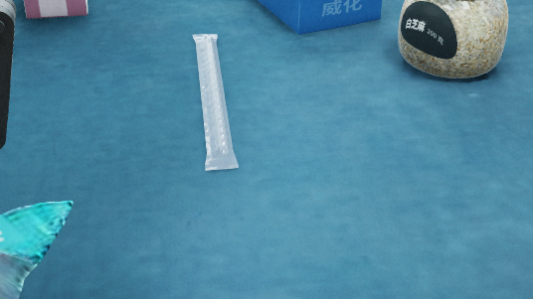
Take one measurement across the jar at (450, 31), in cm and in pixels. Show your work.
True size ≈ 9.3 cm
Opposite edges: (398, 26), (506, 37)
Size in pixels = √((506 - 398)² + (37 - 26)²) = 109 px
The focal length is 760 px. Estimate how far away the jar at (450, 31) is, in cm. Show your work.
Depth = focal length · true size / size in pixels = 760 · 9.3 / 109 = 64.8 cm
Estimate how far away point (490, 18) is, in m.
0.647
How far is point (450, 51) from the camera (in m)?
0.653
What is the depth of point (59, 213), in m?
0.331
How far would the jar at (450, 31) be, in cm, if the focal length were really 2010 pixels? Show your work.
Depth = focal length · true size / size in pixels = 2010 · 9.3 / 109 = 171.5 cm
